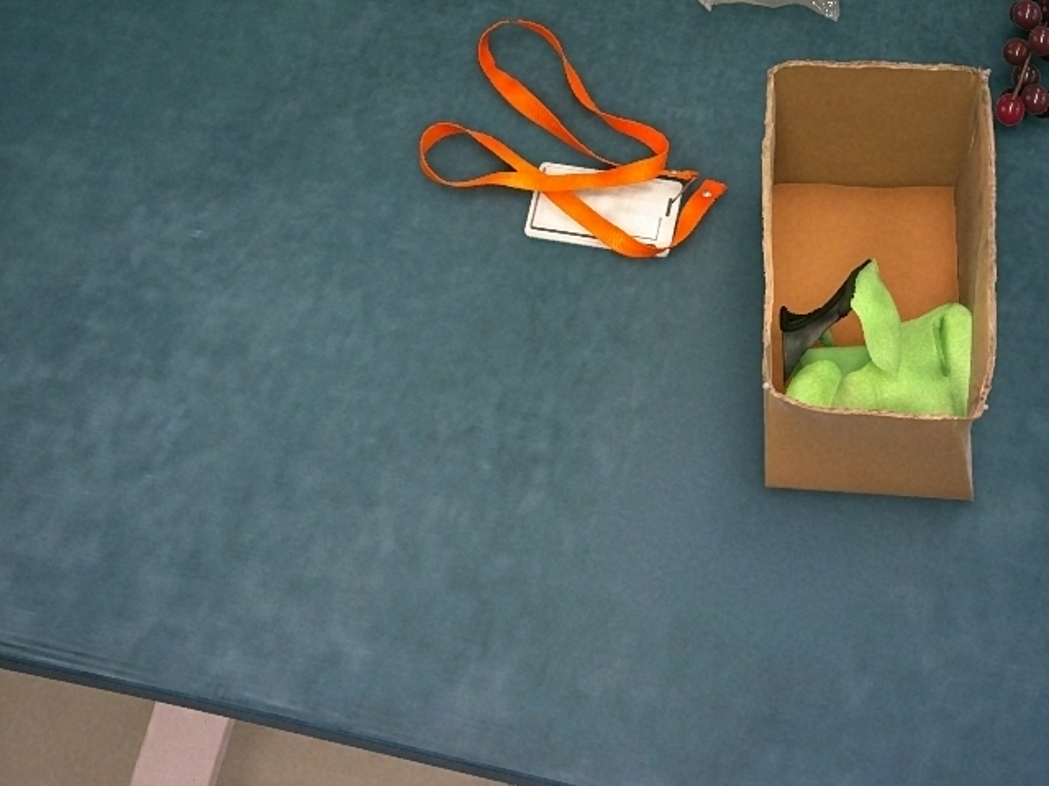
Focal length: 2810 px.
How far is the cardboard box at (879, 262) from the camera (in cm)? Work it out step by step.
Actual span ≈ 27.0 cm
Edge pixels: (879, 60), (879, 494)
Apparent span = 494 - 60 = 434 px
Depth = focal length · actual span / apparent span = 2810 · 27.0 / 434 = 174.8 cm
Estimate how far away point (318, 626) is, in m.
1.772
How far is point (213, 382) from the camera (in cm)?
185.1
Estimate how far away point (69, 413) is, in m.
1.849
